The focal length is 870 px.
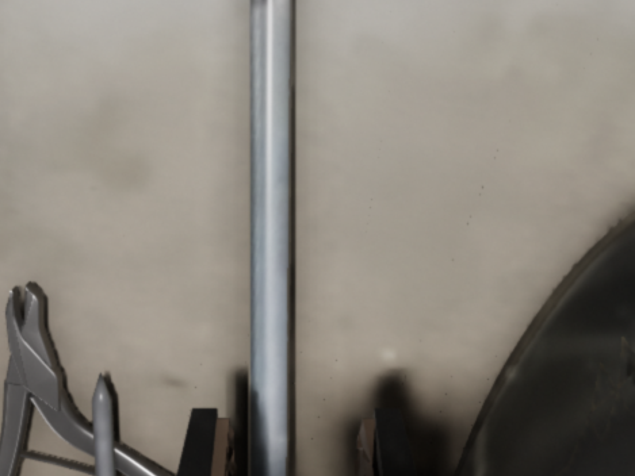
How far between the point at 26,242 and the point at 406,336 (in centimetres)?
7.7

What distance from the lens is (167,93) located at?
0.526 ft

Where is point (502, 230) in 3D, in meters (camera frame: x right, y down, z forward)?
(0.036, -0.001, 0.169)

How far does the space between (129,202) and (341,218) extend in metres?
0.041

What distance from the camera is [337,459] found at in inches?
7.06

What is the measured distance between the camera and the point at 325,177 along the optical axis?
16.5 centimetres

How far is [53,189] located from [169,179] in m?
0.022

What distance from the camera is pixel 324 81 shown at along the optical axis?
0.161m

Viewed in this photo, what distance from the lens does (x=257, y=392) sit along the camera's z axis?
0.163 metres

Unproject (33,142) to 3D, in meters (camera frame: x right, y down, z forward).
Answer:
(-0.054, -0.018, 0.162)

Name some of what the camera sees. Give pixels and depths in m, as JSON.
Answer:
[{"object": "grey nippers", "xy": [31, 372], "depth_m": 0.167}]

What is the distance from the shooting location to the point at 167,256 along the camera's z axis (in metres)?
0.168

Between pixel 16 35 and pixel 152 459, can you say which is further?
pixel 152 459

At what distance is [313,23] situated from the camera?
158mm

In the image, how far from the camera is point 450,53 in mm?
161
